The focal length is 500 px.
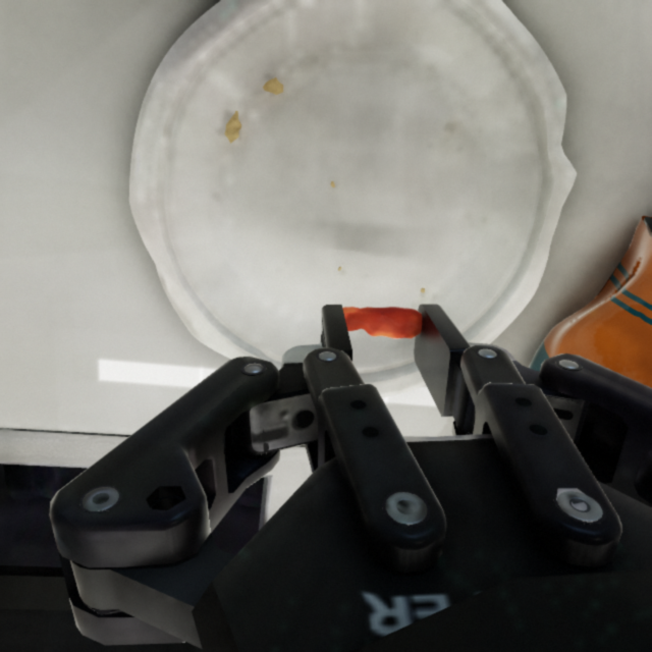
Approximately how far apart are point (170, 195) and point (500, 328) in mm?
128

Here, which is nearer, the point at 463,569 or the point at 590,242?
the point at 463,569

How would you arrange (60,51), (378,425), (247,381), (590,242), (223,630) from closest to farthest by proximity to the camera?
(223,630) < (378,425) < (247,381) < (60,51) < (590,242)

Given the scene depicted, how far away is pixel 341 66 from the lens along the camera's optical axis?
6.53 inches

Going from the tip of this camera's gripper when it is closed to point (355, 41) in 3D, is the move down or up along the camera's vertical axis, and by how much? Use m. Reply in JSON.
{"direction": "up", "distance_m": 0.093}

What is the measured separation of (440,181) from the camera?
18.3 centimetres

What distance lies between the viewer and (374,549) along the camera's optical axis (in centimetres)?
7.0

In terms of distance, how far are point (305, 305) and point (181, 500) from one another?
0.400 feet

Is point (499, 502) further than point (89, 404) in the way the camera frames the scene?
No

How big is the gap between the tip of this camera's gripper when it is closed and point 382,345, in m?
0.03

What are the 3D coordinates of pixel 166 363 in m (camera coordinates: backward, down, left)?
(-0.203, 0.015, 0.064)

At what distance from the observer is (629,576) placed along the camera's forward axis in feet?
0.13

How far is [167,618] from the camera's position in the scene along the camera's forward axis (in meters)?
0.07

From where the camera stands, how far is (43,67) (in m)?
0.16

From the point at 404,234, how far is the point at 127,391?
0.420 ft

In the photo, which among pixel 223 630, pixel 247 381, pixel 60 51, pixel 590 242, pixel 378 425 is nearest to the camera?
pixel 223 630

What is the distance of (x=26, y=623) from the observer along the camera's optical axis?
305 mm

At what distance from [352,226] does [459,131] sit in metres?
0.05

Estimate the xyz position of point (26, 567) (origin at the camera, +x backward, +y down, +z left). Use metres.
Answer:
(-0.565, 0.272, 0.336)

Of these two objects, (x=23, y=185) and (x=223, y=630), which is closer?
(x=223, y=630)

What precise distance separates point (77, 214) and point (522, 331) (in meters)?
0.18

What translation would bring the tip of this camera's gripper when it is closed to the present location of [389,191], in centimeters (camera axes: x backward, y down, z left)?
(-1.0, -5.1, -0.5)

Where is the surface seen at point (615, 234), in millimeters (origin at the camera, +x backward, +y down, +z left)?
(-197, -36, -114)

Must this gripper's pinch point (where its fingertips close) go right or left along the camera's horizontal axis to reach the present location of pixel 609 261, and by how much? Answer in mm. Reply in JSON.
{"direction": "right", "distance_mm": 96}

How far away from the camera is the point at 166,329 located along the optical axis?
0.648ft

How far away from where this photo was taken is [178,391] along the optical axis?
0.21 metres

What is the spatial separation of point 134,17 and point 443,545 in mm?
172
